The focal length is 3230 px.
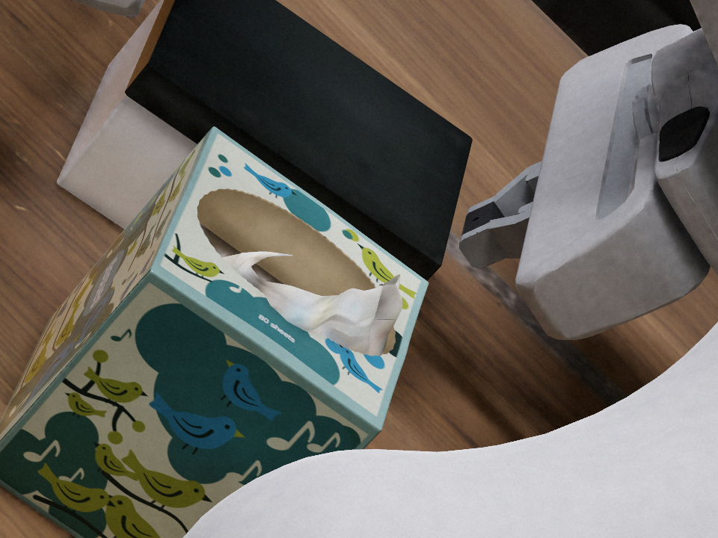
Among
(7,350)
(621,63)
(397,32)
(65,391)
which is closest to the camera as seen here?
(65,391)

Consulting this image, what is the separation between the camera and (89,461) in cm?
127.4

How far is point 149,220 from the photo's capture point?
1.305 m

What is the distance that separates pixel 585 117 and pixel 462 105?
239 mm

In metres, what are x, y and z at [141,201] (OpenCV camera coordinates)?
(-0.098, -0.030, 1.449)

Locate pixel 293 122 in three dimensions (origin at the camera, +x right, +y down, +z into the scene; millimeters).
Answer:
(-29, -66, 1448)

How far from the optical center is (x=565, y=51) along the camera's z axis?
6.023 feet

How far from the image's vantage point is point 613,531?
739 mm

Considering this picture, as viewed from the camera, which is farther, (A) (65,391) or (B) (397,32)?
(B) (397,32)

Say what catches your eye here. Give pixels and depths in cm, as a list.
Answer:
- tissue (330,313): 125.5 cm

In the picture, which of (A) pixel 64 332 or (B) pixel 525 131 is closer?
(A) pixel 64 332

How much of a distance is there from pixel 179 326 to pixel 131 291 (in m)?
0.023

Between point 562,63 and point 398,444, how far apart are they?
16.19 inches

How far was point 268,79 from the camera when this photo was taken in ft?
4.788

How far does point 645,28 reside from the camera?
1840 mm

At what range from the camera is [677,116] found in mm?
1393

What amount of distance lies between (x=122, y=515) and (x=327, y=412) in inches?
4.03

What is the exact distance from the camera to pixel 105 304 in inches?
50.08
